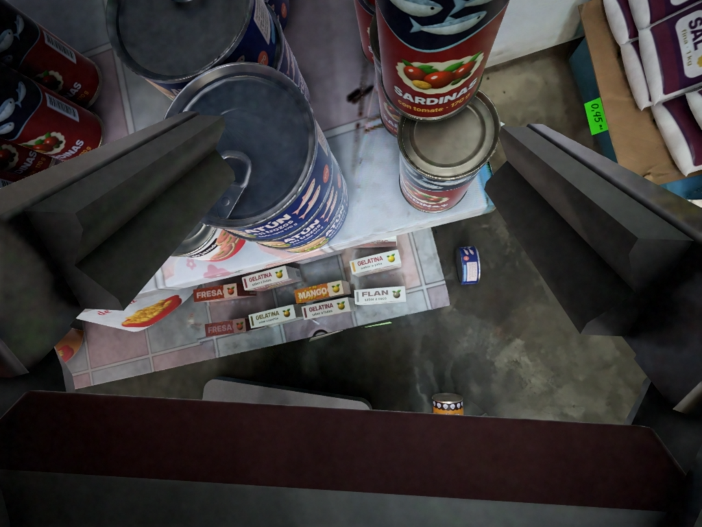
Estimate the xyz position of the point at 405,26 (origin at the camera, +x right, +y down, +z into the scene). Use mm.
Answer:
(20, -87, 124)

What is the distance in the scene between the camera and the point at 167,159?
2.80 inches

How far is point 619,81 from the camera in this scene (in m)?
0.639

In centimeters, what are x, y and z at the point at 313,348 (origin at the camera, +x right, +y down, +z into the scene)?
(-9.5, 21.7, 86.4)

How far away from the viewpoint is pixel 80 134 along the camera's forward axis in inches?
11.70

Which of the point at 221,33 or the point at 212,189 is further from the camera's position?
the point at 221,33

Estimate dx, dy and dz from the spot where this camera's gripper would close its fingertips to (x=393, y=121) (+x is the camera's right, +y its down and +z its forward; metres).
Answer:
(0.028, -0.064, 0.138)

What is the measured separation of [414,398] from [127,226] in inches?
33.27

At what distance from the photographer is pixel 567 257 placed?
6.6 cm

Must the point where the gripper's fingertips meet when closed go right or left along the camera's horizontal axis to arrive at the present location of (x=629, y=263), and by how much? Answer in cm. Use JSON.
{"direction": "right", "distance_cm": 3.7}

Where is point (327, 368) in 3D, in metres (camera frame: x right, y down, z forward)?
(-0.060, 0.263, 0.855)

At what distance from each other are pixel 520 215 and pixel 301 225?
0.142 meters

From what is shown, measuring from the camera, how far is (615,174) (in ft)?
0.211

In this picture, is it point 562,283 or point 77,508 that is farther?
point 562,283

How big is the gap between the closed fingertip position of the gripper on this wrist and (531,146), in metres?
0.054

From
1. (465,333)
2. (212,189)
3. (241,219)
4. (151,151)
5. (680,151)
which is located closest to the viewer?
(151,151)

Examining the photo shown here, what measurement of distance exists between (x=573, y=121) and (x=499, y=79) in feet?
0.676

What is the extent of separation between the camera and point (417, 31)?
12.4 centimetres

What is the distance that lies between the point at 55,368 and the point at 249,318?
61.3cm

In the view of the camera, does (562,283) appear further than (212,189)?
No

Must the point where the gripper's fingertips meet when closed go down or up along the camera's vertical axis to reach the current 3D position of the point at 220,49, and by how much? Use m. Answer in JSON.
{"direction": "up", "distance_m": 0.074}

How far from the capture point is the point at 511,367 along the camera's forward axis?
0.792 m

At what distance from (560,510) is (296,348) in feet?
2.915

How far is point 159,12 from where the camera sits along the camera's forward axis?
19.3cm

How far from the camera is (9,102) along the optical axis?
244 mm

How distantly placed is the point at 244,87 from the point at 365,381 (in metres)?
0.767

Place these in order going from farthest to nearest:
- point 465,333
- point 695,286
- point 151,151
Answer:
point 465,333 → point 151,151 → point 695,286
